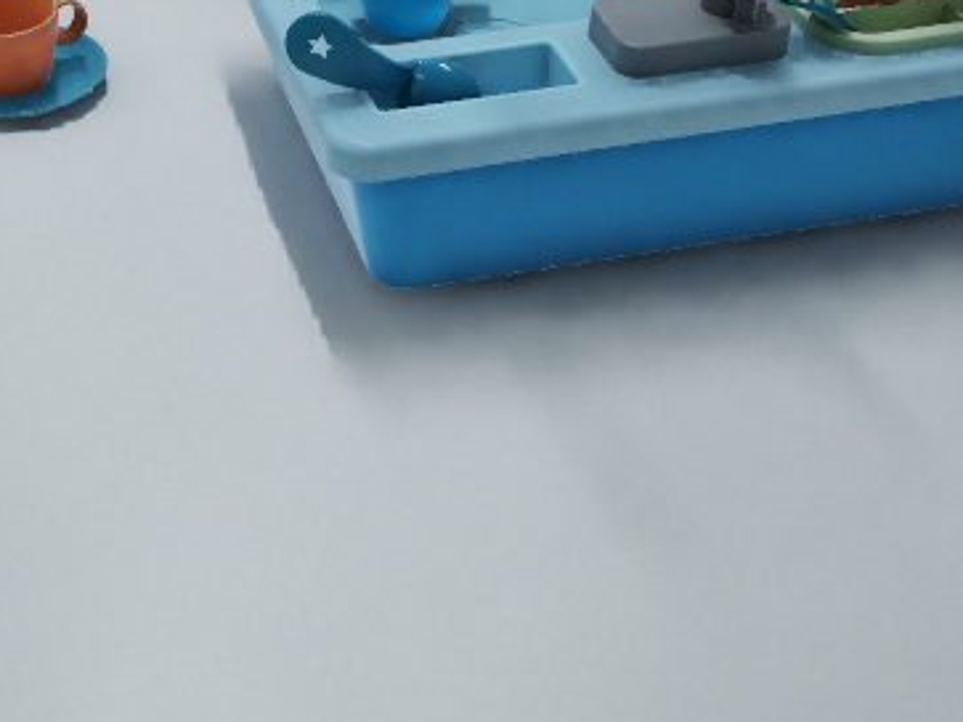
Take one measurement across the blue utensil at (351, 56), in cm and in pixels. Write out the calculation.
True size ≈ 8.3 cm
Edges: (286, 31), (464, 100)
Size in pixels = sqrt((464 - 286)^2 + (100 - 31)^2) = 191 px
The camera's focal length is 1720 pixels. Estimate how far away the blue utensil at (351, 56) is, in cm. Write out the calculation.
Depth = focal length * true size / size in pixels = 1720 * 8.3 / 191 = 74.7 cm
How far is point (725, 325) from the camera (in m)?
0.775
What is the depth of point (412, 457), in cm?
70.2
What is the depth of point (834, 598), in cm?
64.1
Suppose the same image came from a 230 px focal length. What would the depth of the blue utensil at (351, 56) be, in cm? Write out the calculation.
Depth = focal length * true size / size in pixels = 230 * 8.3 / 191 = 10.0 cm
